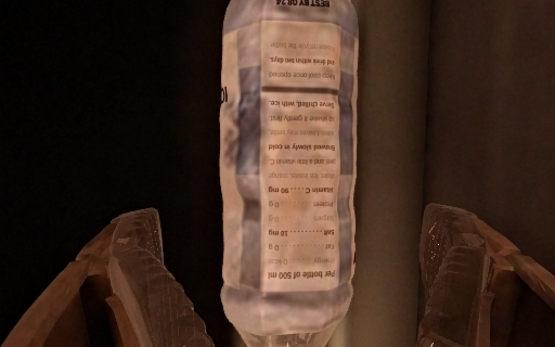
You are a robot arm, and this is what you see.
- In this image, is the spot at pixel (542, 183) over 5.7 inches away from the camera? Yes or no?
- no
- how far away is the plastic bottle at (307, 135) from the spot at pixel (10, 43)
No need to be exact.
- about 7 inches
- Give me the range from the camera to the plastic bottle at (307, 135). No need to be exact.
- about 6 inches
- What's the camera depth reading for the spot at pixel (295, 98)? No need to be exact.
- about 6 inches
